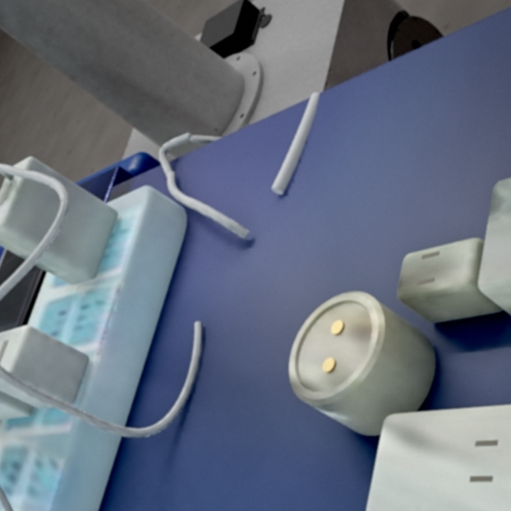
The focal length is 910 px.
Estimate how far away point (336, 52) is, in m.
1.35
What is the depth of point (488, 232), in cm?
27.6
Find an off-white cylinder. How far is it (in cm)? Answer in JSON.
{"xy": [352, 332], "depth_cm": 30.1}
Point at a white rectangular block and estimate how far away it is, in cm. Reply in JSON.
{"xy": [507, 467], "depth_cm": 23.5}
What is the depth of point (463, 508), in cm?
24.0
